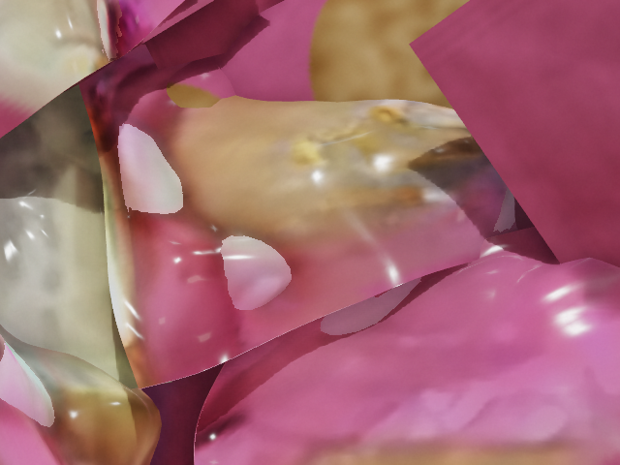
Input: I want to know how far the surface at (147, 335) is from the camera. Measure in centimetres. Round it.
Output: 31
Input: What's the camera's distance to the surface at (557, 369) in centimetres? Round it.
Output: 30
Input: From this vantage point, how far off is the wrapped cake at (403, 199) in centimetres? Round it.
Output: 32
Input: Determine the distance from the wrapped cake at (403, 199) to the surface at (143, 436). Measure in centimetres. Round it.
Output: 7
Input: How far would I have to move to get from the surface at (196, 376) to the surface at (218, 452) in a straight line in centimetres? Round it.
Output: 2
